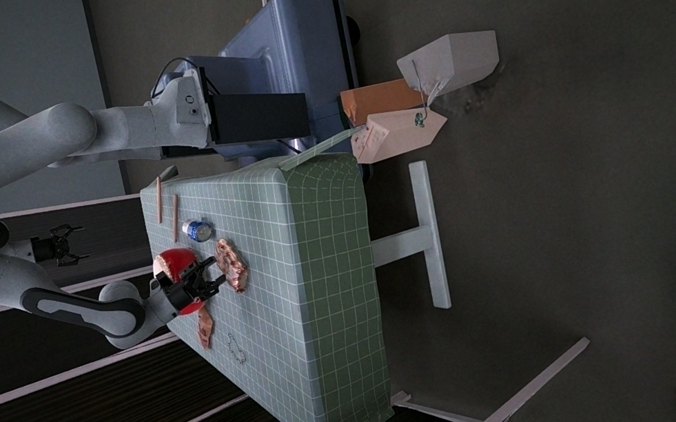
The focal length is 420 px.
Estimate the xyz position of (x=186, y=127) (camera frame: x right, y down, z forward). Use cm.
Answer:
(-41.5, -23.1, 114.1)

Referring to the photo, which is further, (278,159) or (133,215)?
(133,215)

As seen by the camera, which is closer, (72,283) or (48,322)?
(48,322)

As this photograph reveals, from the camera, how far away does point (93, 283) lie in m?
2.29

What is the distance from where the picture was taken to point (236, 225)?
1.18 m

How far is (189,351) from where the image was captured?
81.64 inches

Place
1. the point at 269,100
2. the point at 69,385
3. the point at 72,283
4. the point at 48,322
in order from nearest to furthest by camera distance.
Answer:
the point at 269,100 < the point at 69,385 < the point at 48,322 < the point at 72,283

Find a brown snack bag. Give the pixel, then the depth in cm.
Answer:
(205,341), 156.7 cm

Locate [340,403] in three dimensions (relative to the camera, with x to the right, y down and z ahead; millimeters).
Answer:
(6, 486, 1042)

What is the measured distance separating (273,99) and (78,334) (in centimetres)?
161.8

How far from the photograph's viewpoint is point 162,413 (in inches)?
71.18

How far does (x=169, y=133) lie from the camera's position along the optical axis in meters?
1.14

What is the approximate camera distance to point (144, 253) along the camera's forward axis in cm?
250.7

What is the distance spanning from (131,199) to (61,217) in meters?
0.39

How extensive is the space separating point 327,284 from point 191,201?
2.257 ft

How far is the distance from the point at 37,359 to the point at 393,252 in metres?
1.72

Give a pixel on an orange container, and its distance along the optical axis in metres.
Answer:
[375,93], 1.386 metres

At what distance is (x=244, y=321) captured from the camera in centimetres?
126.7

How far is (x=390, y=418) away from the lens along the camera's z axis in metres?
1.65

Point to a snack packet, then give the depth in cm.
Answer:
[237, 270], 114.2 cm
